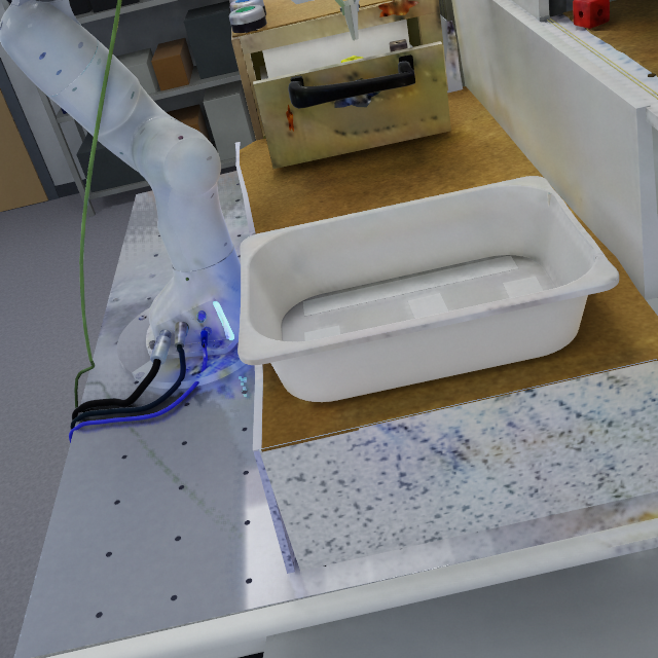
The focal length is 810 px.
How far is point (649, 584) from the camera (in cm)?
88.2
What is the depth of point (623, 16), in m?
1.102
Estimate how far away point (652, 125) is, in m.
0.847
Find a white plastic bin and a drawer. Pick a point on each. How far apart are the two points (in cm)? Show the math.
White plastic bin: at (324, 302), depth ≈ 110.1 cm
Drawer: at (361, 108), depth ≈ 148.3 cm
Offset in the image plane ≈ 37.3 cm
Depth offset = 148.3 − 110.1 = 38.2 cm
Distance = √(offset in the image plane² + depth offset²) = √(37.3² + 38.2²) = 53.4 cm
